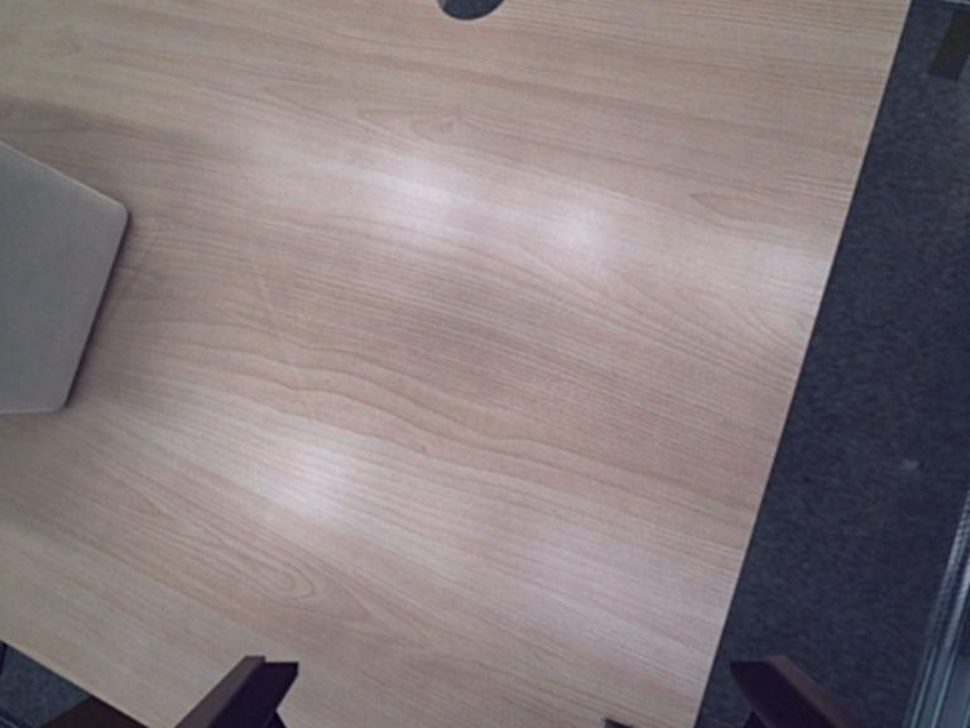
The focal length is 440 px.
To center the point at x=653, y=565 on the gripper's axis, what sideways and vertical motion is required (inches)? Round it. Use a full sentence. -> It's 3 in right and 1 in down in the gripper's frame.
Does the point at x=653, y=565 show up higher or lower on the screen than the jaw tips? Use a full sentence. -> The point at x=653, y=565 is higher in the picture.
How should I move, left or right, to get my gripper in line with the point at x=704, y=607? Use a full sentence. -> Aligning the TCP with the point at x=704, y=607 requires a shift to the right.
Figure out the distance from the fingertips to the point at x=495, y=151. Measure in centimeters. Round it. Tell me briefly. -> The point at x=495, y=151 lies roughly 26 cm from the fingertips.
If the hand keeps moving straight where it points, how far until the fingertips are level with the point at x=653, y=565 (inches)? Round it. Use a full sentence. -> Moving straight along its axis, the tool tip reaches the level of the point at x=653, y=565 after 5 in.
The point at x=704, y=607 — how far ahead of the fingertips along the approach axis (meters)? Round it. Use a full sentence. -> The approach-axis offset between the TCP and the point at x=704, y=607 is 0.12 m.
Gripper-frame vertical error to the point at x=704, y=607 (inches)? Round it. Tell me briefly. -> It's 2 in down.
